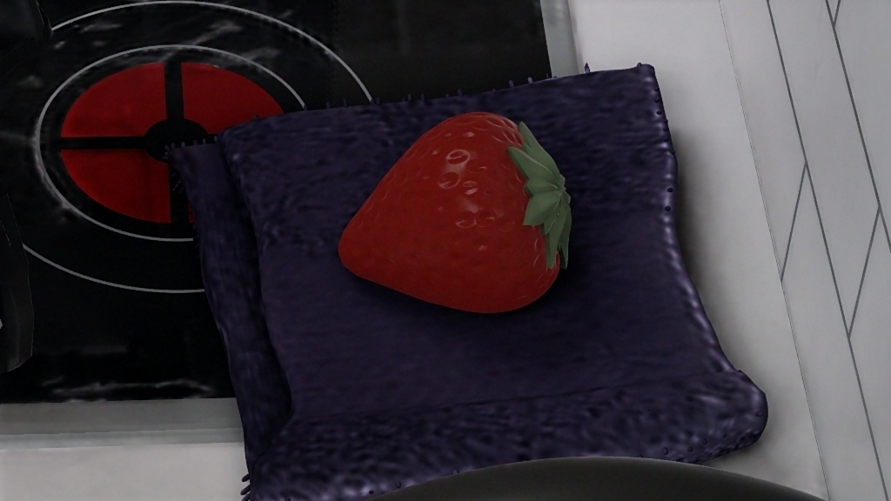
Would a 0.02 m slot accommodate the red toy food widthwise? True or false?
false
